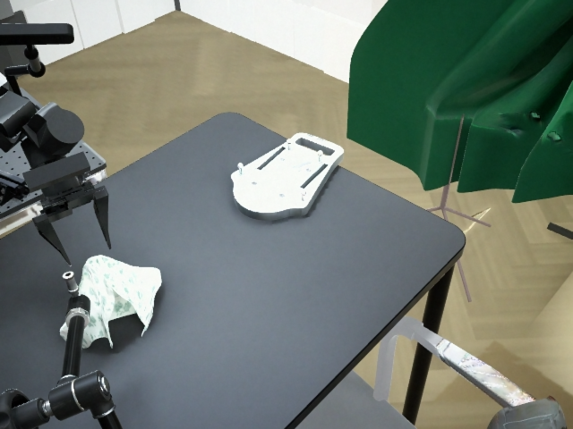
Input: Could you estimate how far the white plate @ 285,166 is from the camera, in meters?
Output: 1.298m
Input: Please tell me the depth of the surface at 108,296 as seen from the camera. (Unit: meters)
Output: 0.967m
Input: Is it the surface at 351,204 or the white cloth @ 134,287 that's farther from the camera?
Output: The surface at 351,204
Input: How far are the surface at 351,204 and the surface at 419,272 from each other, in meters?
Output: 0.218m
Input: Please report the distance between the lens and the surface at 419,272. (Unit: meters)
Output: 1.095m
Input: What's the camera's distance to the surface at 346,316, in meters?
Output: 1.025m
Input: how far the white plate @ 285,166 from the white cloth @ 134,287
(Unit: meters)
Output: 0.436m
Input: Distance of the surface at 392,303 from the lens, in meters?
Output: 1.044m
